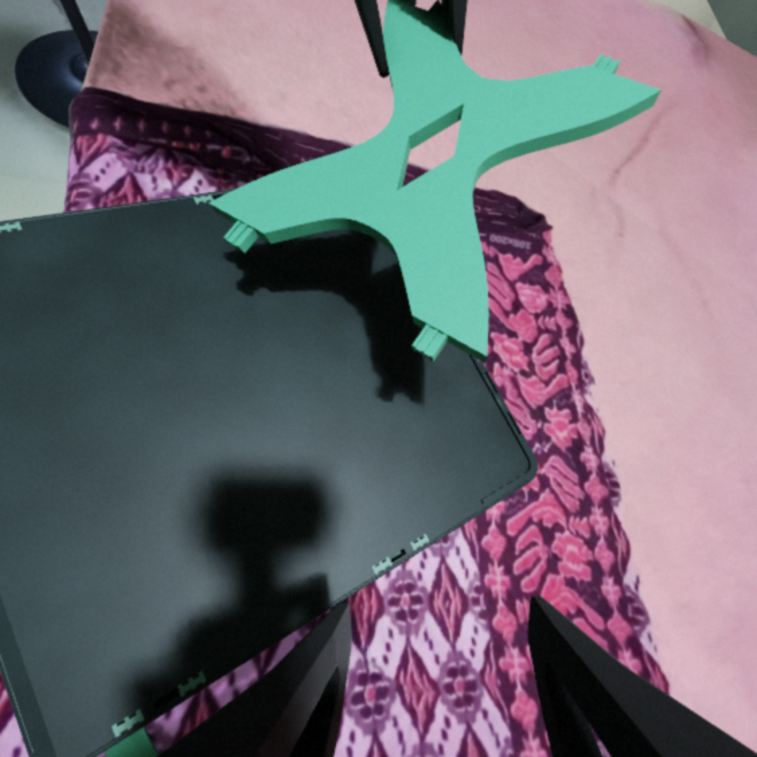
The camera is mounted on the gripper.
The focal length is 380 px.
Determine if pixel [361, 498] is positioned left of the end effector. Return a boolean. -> true
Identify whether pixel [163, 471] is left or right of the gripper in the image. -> left
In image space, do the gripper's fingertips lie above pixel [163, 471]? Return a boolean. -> False.
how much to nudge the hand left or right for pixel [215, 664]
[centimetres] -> Approximately 8.0 cm left.
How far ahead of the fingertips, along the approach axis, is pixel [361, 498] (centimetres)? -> Around 7.0 cm forward.
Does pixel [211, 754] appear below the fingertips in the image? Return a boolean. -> True.
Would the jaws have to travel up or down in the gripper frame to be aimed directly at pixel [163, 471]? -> Move the gripper up.
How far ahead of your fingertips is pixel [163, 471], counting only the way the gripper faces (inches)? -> About 2.1 in.
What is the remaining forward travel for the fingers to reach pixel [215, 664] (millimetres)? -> I'd say 22 mm.
